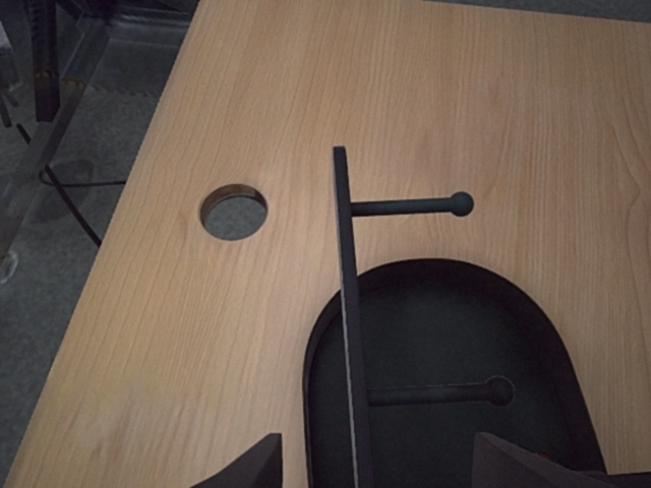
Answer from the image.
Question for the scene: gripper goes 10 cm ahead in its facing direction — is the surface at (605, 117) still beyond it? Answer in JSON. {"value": true}
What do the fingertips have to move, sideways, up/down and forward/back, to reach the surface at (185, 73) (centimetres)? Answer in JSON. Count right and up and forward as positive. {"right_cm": -13.0, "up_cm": 10.3, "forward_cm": 38.6}
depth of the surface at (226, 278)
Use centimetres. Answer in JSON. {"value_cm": 38.3}
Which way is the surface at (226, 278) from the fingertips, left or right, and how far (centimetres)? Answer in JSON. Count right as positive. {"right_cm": -7.9}
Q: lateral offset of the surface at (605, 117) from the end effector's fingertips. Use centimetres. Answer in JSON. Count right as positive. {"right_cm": 21.3}
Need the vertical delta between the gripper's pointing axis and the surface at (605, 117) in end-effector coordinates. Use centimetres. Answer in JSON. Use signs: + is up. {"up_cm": 6.7}
